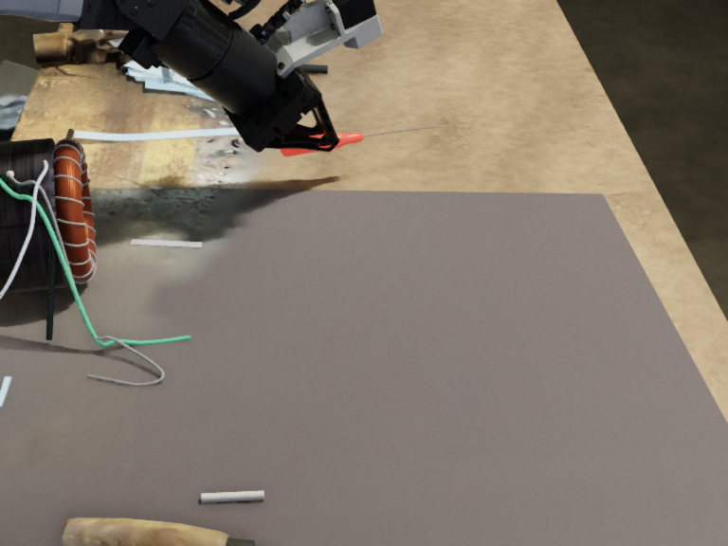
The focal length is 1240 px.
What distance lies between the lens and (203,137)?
1.12 metres

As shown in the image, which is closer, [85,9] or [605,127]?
[85,9]

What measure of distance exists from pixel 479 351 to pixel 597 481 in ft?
0.47

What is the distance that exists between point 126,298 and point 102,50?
1.367 ft

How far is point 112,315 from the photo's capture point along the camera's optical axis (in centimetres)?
89.4

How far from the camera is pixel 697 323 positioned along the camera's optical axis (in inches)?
35.22

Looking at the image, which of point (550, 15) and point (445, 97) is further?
point (550, 15)

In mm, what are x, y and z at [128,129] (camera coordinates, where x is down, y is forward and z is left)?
(-132, 1133, 216)

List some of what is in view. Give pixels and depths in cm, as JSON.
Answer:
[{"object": "pale blue-white strips", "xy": [148, 83], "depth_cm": 120.1}, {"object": "long white strip", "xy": [114, 136], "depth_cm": 111.6}]

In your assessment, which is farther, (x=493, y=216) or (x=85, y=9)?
(x=493, y=216)

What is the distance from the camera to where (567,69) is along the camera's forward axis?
1.25 m

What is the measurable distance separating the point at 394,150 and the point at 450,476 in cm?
41.9

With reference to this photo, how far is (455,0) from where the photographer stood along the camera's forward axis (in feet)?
4.59

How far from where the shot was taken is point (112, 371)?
84.1 cm

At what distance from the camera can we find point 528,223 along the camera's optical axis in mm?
1005

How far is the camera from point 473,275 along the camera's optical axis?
0.94 metres

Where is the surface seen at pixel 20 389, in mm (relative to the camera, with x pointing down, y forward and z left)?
(77, 824, 229)

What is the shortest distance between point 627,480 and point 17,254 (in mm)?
436
